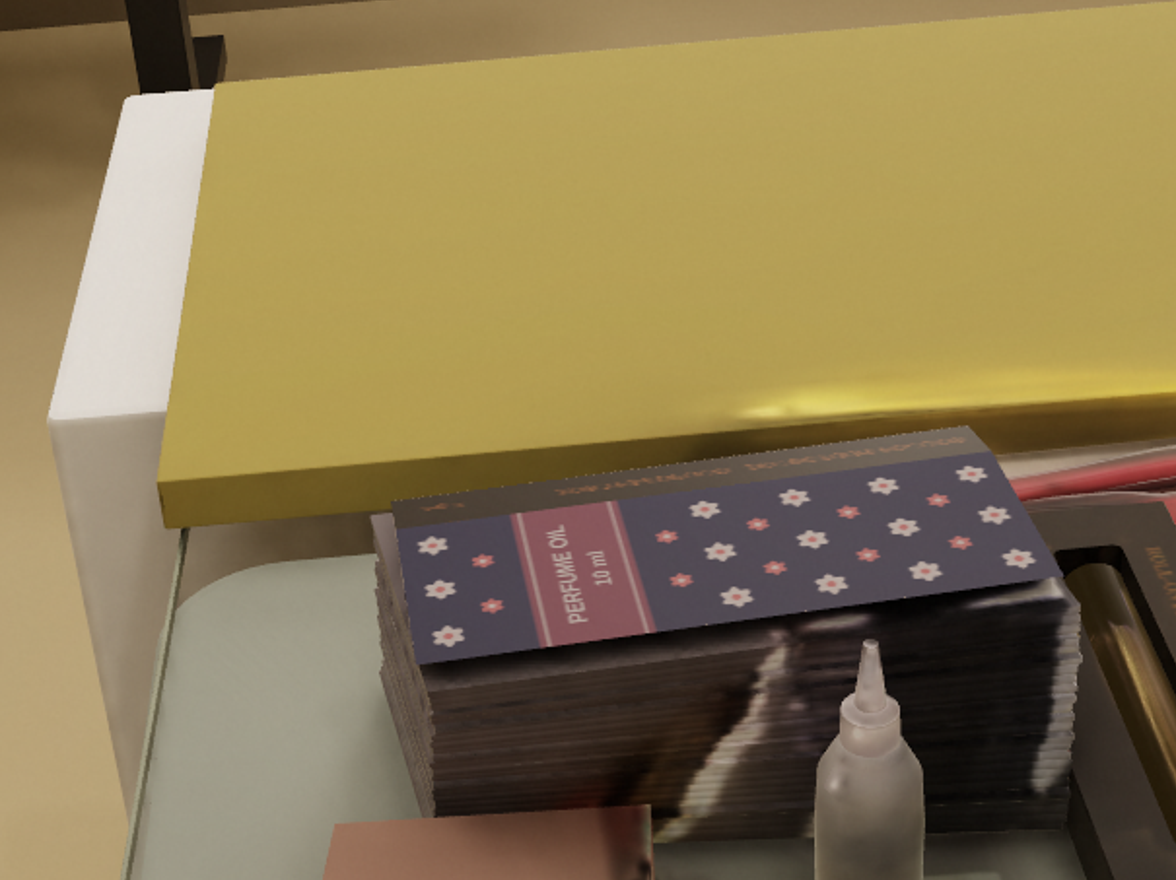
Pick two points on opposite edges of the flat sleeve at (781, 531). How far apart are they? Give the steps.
Real span ≈ 16.4 cm
Edge pixels: (402, 583), (1019, 499)
Span in pixels = √((1019 - 402)² + (583 - 499)²) = 623 px
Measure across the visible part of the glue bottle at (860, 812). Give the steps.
Real span ≈ 2.7 cm
Edge pixels: (814, 812), (925, 812)
Span in pixels = 925 - 814 = 111 px
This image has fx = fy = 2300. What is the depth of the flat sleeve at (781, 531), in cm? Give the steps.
Depth = focal length · real span / span in pixels = 2300 · 16.4 / 623 = 60.5 cm
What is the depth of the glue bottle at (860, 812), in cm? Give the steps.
Depth = focal length · real span / span in pixels = 2300 · 2.7 / 111 = 55.9 cm
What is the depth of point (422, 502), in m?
0.633
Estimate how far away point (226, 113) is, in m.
1.005
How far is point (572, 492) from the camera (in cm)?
62.9
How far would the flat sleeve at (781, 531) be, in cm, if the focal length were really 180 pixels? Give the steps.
Depth = focal length · real span / span in pixels = 180 · 16.4 / 623 = 4.7 cm
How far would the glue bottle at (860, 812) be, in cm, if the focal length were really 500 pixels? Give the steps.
Depth = focal length · real span / span in pixels = 500 · 2.7 / 111 = 12.2 cm
